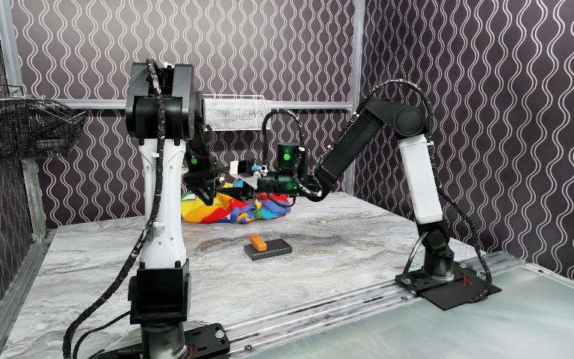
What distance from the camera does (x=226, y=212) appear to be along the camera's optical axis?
1.132 m

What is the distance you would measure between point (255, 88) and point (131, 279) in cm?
97.0

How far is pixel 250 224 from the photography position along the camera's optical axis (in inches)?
44.96

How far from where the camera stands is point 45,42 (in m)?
1.022

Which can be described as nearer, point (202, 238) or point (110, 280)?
point (110, 280)

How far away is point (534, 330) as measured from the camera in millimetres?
629

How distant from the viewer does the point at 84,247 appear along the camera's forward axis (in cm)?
94.1

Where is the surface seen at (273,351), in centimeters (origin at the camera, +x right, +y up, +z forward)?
(-2.3, -28.4, 56.6)

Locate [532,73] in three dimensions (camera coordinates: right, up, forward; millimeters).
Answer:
(603, 260, 840)

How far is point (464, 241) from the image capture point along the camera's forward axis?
1.084 m

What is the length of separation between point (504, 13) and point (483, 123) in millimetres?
284

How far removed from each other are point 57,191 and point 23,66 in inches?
15.17

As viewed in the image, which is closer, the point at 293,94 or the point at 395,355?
the point at 395,355

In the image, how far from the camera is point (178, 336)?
0.521 metres

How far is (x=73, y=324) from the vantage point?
0.456 m

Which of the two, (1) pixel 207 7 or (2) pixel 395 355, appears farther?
(1) pixel 207 7

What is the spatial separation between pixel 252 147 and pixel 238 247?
533 millimetres
